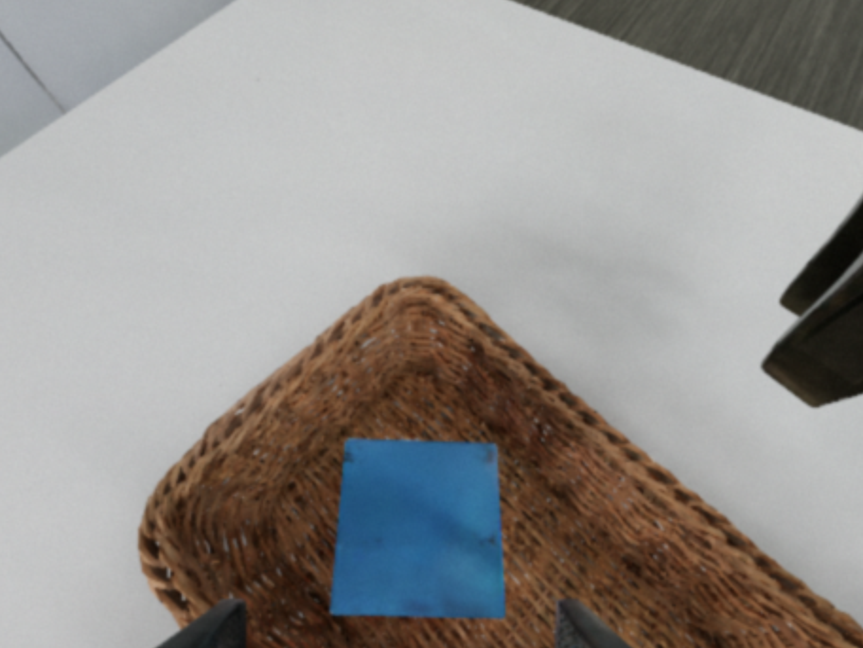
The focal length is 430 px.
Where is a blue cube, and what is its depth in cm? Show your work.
Location: (398, 514)
Edges: (337, 526), (501, 530)
Size in the image = √((501 − 337)² + (530 − 526)²) = 164 px
Physical size ≈ 5.0 cm
Distance from the camera = focal length × physical size ÷ size in the image = 430 × 5.0 ÷ 164 = 13.1 cm
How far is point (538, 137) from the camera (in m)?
0.37
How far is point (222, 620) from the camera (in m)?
0.10
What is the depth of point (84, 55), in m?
0.37
